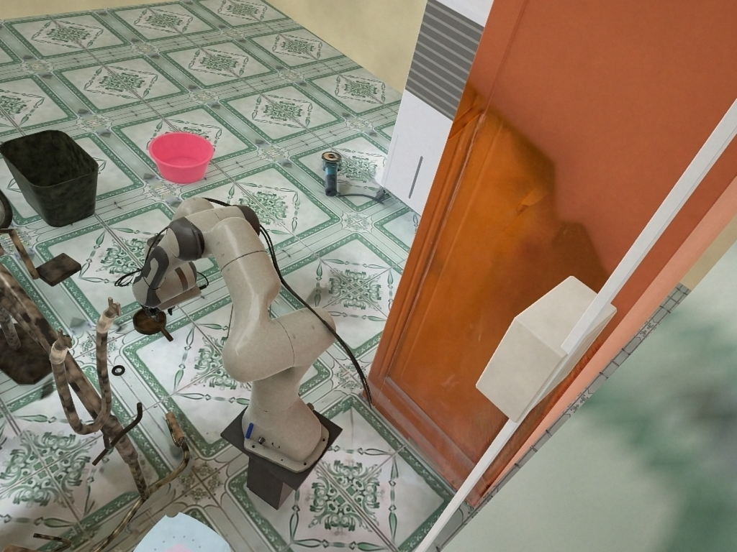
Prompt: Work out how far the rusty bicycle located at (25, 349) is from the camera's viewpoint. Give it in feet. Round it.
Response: 6

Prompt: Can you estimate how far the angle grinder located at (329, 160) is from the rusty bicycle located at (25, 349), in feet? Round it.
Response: 5

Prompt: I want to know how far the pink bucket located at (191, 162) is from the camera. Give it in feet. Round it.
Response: 9

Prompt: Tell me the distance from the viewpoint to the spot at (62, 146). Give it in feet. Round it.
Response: 7

